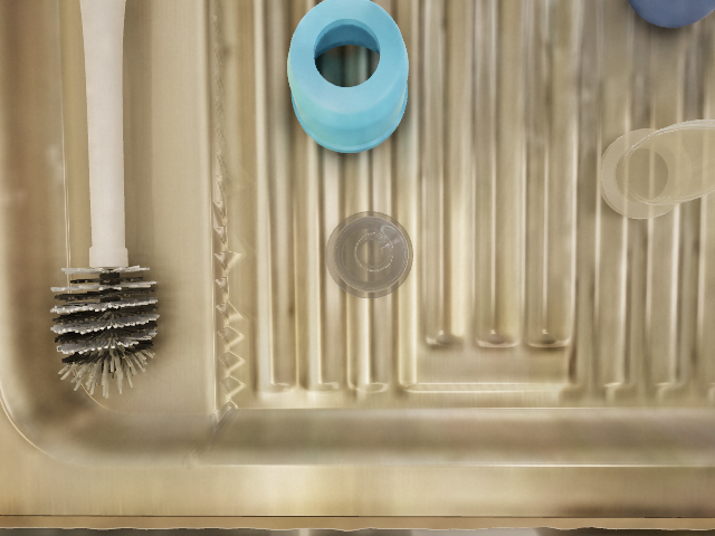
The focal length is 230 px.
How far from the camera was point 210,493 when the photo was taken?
0.291ft

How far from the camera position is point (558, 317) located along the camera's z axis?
0.105 meters

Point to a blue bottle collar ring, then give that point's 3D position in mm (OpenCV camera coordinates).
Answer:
(372, 28), at (5, -84, 80)

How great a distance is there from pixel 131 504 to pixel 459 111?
0.691 feet

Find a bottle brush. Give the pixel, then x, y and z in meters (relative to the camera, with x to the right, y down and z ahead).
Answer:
[102, 333], at (-0.096, 0.025, 0.087)

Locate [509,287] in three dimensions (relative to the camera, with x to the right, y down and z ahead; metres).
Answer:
(0.070, 0.009, 0.105)

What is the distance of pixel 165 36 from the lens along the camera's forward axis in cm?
10.2

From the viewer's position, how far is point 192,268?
10.4 centimetres

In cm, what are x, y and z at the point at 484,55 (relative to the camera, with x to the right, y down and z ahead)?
(5.7, -9.5, 10.2)

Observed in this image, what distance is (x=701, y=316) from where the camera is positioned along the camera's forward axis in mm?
105

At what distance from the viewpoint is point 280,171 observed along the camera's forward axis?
0.343ft

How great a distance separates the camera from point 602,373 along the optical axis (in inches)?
4.18

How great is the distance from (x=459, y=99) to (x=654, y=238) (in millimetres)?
109

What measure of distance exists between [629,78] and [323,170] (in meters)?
0.140

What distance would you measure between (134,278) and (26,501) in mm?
96

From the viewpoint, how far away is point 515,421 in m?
0.103
